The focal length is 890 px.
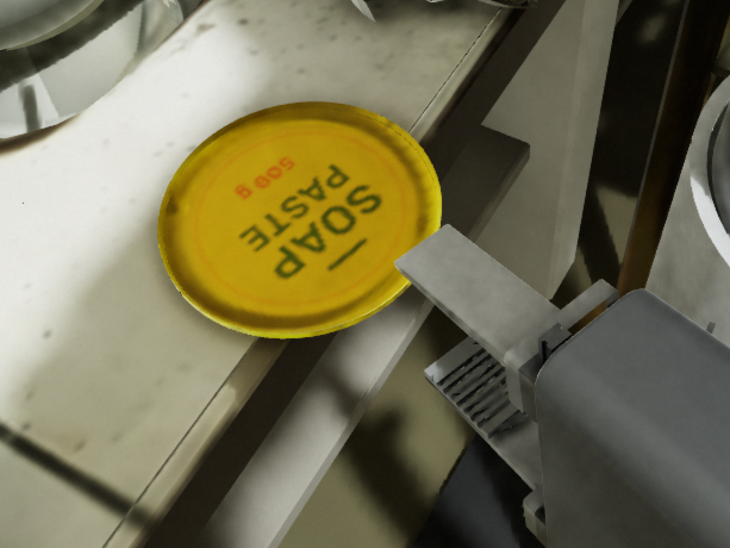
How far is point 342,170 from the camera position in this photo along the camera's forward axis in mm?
406

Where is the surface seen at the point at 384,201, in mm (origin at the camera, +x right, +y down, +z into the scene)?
(9, -32, 394)

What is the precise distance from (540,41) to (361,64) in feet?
1.653

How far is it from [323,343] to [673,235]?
166 mm

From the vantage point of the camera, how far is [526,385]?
23.6 cm

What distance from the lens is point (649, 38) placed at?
5.096 feet

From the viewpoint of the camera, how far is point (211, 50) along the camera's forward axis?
46.3 cm

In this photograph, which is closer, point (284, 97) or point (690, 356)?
point (690, 356)

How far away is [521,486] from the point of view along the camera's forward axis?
43.55 inches

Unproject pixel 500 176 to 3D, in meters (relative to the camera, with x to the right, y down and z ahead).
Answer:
(0.156, -0.111, 1.013)

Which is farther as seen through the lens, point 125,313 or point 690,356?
point 125,313

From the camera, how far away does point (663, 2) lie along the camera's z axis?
1.596 m

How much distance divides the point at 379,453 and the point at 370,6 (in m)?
0.825

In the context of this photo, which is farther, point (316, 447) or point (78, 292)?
point (316, 447)

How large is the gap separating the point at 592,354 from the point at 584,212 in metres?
1.194

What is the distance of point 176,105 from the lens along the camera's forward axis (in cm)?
44.5

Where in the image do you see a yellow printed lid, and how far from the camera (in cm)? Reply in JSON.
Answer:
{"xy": [365, 192], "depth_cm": 39.8}

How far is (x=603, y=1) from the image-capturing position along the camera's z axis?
858 millimetres
